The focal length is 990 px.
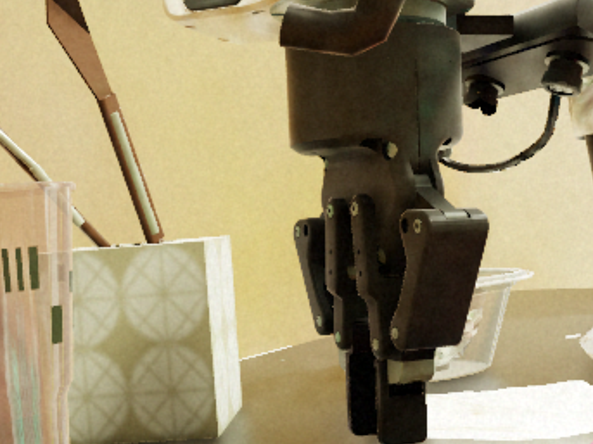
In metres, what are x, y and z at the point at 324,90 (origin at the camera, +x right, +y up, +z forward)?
(0.011, 0.052, 0.405)

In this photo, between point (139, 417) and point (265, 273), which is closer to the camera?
point (139, 417)

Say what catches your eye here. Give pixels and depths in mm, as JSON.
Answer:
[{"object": "tall cup", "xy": [4, 329], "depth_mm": 500}, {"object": "white napkin", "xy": [459, 415], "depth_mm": 640}]

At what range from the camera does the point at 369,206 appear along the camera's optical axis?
411 mm

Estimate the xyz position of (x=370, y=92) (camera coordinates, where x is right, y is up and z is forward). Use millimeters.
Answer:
(29, 51, 397)

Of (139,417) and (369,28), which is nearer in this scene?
(369,28)

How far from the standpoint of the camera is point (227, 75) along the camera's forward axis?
1.033 m

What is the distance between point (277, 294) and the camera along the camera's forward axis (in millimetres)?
1078

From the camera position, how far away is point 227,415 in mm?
685

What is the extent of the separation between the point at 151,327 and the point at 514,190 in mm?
1078

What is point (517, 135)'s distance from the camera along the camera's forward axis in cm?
164.4

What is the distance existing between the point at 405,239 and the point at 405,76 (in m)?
0.065

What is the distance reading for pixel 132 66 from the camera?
0.922 meters

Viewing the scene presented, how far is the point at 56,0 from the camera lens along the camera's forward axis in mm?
637

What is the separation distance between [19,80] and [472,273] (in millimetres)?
538

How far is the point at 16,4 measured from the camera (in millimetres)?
819

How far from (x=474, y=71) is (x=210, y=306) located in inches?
9.96

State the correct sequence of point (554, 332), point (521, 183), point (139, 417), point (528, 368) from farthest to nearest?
point (521, 183), point (554, 332), point (528, 368), point (139, 417)
